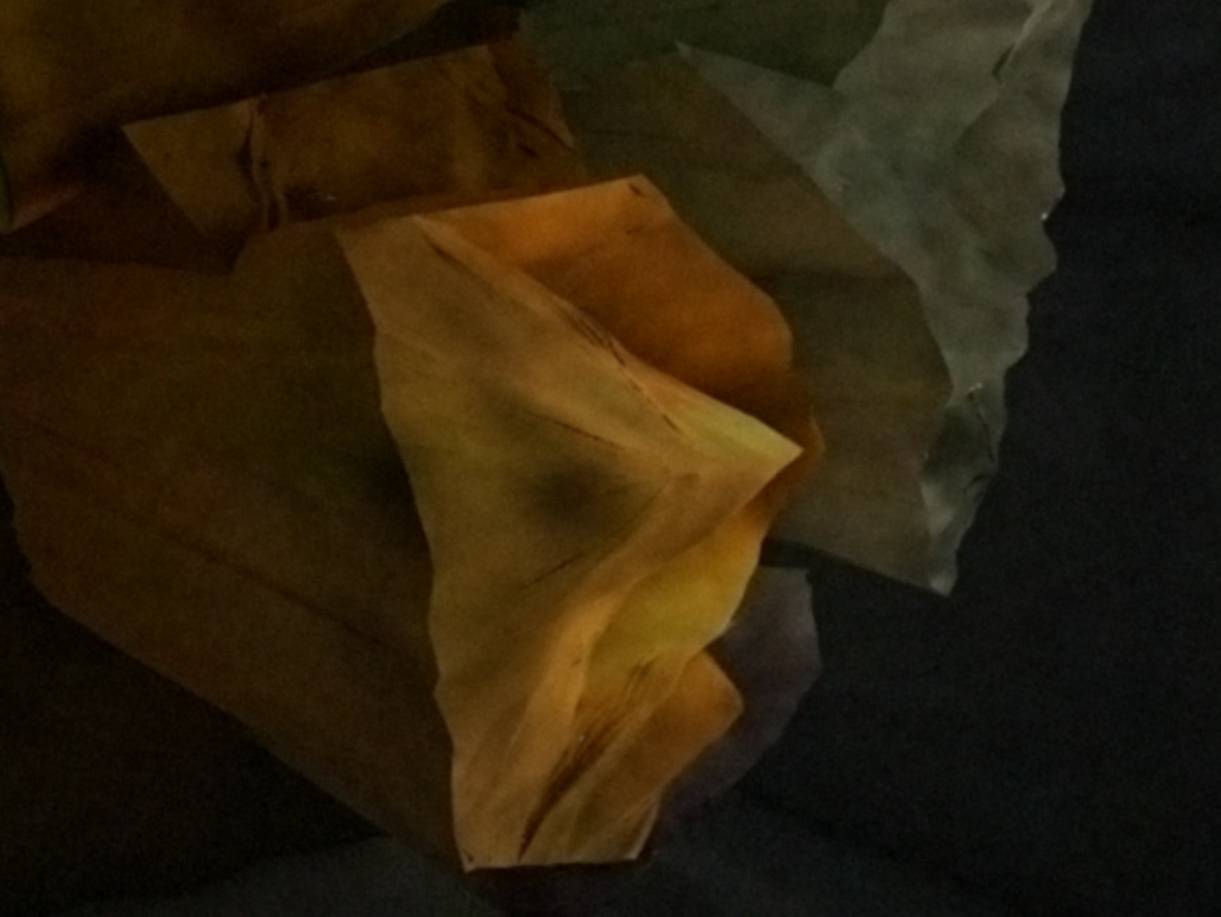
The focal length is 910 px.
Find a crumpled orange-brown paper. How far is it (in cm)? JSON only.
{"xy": [491, 573], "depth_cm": 6.8}
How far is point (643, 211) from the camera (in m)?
0.098
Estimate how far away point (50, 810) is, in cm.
14.9
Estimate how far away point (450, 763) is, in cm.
7.6
